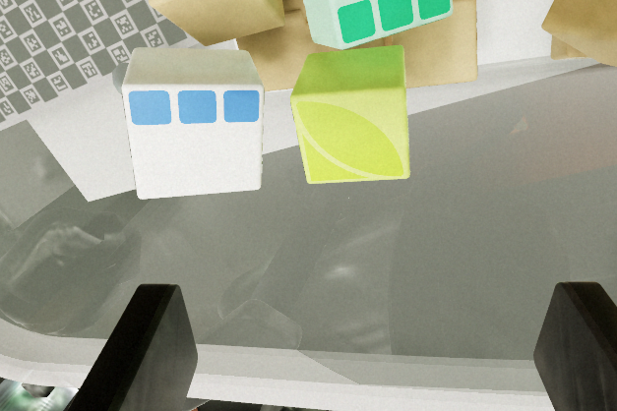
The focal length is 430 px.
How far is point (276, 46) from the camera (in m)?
0.302
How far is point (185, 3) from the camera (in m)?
0.221
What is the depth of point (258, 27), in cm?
25.6
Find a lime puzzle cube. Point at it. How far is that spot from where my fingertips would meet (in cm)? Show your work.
Where the fingertips would meet: at (365, 293), depth ≈ 8.8 cm
Lime puzzle cube: at (355, 88), depth ≈ 20.3 cm
Ahead = object depth − fingertip depth = 20.3 − 8.8 = 11.5 cm
Right of the fingertips ≈ 0.2 cm
Down from the fingertips ≈ -6.6 cm
Distance = √(ahead² + right² + down²) = √(11.5² + 0.2² + (-6.6)²) = 13.3 cm
